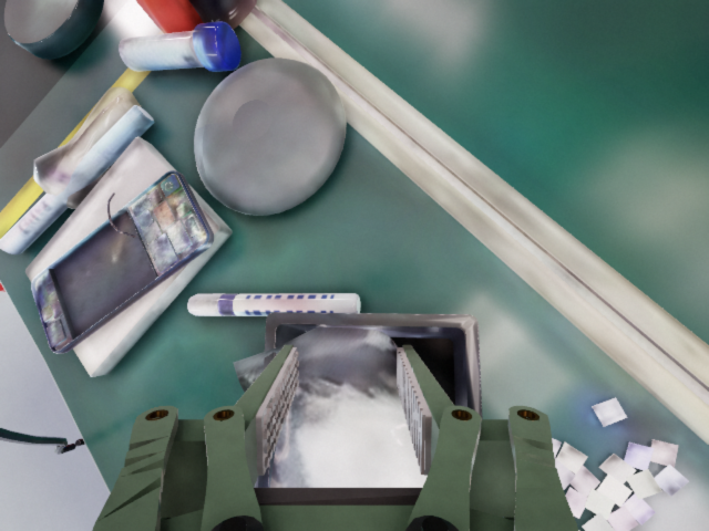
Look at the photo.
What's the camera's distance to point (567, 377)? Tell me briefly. The range from the camera to point (567, 377) is 197 mm.
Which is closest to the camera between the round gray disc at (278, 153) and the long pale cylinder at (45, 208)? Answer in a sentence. Looking at the round gray disc at (278, 153) and the long pale cylinder at (45, 208), what sits nearer the lens is the round gray disc.
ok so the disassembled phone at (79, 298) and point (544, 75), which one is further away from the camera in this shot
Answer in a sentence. Of the disassembled phone at (79, 298) and point (544, 75), the camera is farther from the disassembled phone at (79, 298).
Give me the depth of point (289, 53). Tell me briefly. Measured from the camera, point (289, 53) is 277 mm away.
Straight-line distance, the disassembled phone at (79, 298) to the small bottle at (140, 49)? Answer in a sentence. In the real scene, the disassembled phone at (79, 298) and the small bottle at (140, 49) are separated by 221 mm, point to point.
